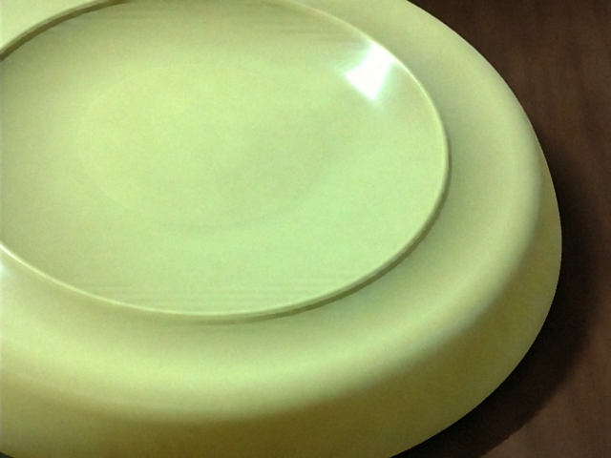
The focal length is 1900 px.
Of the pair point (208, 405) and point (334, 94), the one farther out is point (334, 94).
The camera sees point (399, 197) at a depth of 0.458 m.
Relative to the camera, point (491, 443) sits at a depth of 0.435 m.
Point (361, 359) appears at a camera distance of 0.420 m.
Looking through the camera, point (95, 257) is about 0.437 m away.
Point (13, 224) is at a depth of 0.443 m.
